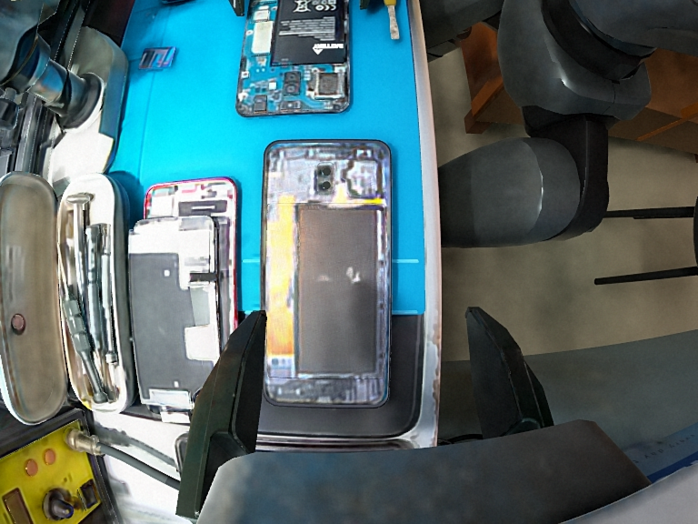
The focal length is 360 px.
Query: By what amount is the surface at column 581, row 182 deeper than the case screwdriver at column 96, row 345?
Result: 4.6 centimetres
Query: By what amount is the surface at column 574, row 284 deeper than the disassembled phone screen at column 171, row 289?
Result: 73.7 centimetres
Query: By what amount is the surface at column 558, row 300 deeper than the dark grey cable at column 154, row 474?
Result: 74.8 centimetres
Query: By what amount is the screwdrivers at column 106, row 277 deeper than the surface at column 588, row 5?
Result: 7.0 centimetres
Query: By what amount is the surface at column 659, row 83 deeper than the disassembled phone chassis at column 314, row 38?
Result: 40.3 centimetres
Query: Tell me the distance from the camera to the surface at column 174, row 407.
Result: 19.9 centimetres
Query: What's the distance from my viewpoint to the surface at column 311, row 397?
Result: 20.5 centimetres
